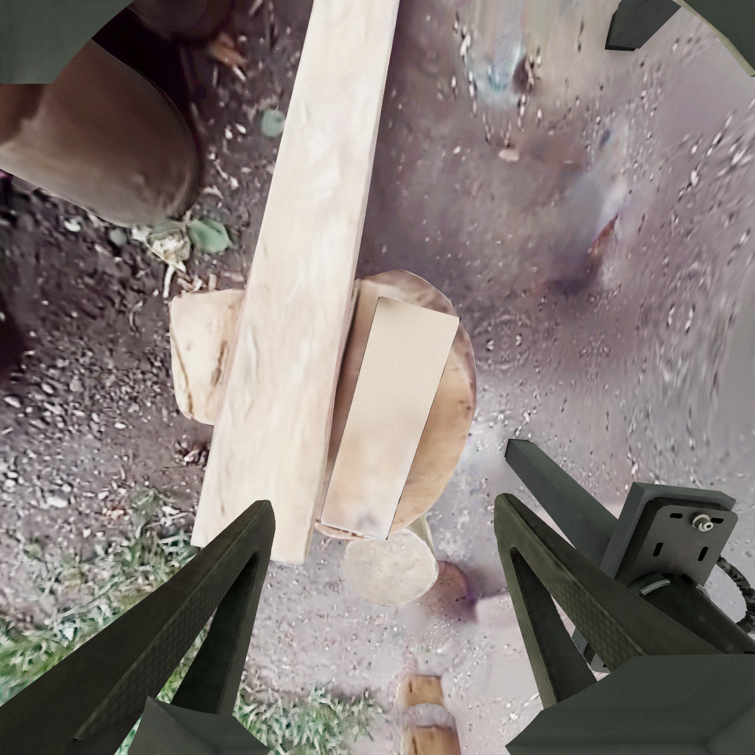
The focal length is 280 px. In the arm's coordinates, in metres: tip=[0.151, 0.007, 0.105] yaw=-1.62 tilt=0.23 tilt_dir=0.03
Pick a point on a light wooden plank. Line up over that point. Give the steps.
Light wooden plank: pixel (325, 217)
Going straight down, the gripper lands at: (382, 412)
Gap right in the image ≈ -0.041 m
Gap up in the image ≈ 0.131 m
Image right, in the arm's axes = (cos(yaw), sin(yaw)) = (cos(-1.62), sin(-1.62)) = (-0.049, -0.999)
Image up, in the arm's axes = (-sin(yaw), cos(yaw)) = (0.999, -0.049)
Move = gap right * image right + gap up * image up = -0.041 * (-0.049, -0.999) + 0.131 * (0.999, -0.049) = (0.133, 0.035) m
Target = tip + move = (0.151, 0.007) + (0.133, 0.035) = (0.284, 0.042) m
Length of the move = sqrt(0.133^2 + 0.035^2) = 0.138 m
Lined up already (within 0.02 m)? 0.138 >= 0.02, so no
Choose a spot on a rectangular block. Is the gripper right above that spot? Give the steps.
Rectangular block: pixel (361, 481)
Going straight down, the gripper lands at: (382, 412)
Gap right in the image ≈ -0.016 m
Gap up in the image ≈ -0.053 m
Image right, in the arm's axes = (cos(yaw), sin(yaw)) = (cos(-1.62), sin(-1.62)) = (-0.049, -0.999)
Image up, in the arm's axes = (-sin(yaw), cos(yaw)) = (0.999, -0.049)
Move = gap right * image right + gap up * image up = -0.016 * (-0.049, -0.999) + (-0.053) * (0.999, -0.049) = (-0.052, 0.019) m
Target = tip + move = (0.151, 0.007) + (-0.052, 0.019) = (0.099, 0.026) m
Length of the move = sqrt((-0.052)^2 + 0.019^2) = 0.055 m
Lined up (within 0.02 m)? 0.055 >= 0.02, so no
